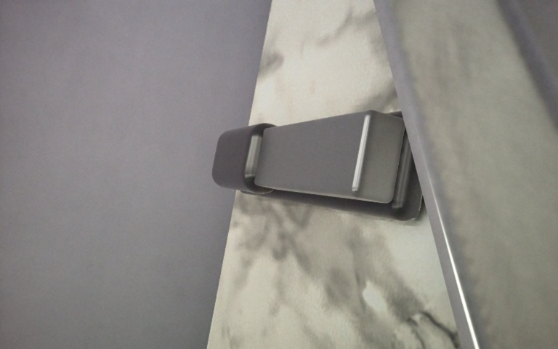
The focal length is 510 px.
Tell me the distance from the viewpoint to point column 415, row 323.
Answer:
13.6 centimeters
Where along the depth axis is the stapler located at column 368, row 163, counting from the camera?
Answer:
13.6 centimeters
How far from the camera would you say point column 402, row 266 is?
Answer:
14.6 centimeters
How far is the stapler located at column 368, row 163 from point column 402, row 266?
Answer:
3.3 centimeters
